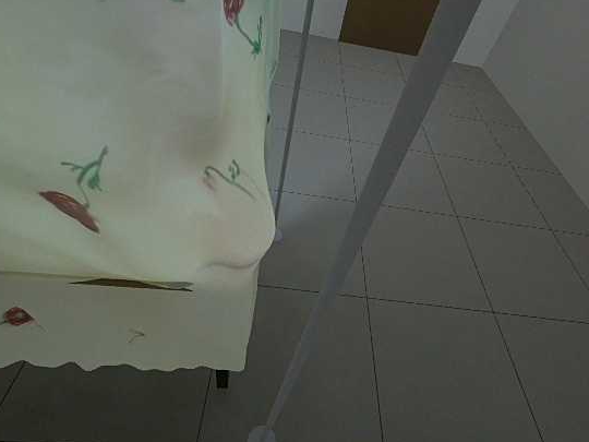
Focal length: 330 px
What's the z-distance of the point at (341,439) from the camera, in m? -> 1.09 meters
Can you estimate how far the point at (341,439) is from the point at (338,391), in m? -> 0.15 meters
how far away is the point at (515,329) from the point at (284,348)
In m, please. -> 1.05 meters
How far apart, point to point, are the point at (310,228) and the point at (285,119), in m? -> 0.98 meters
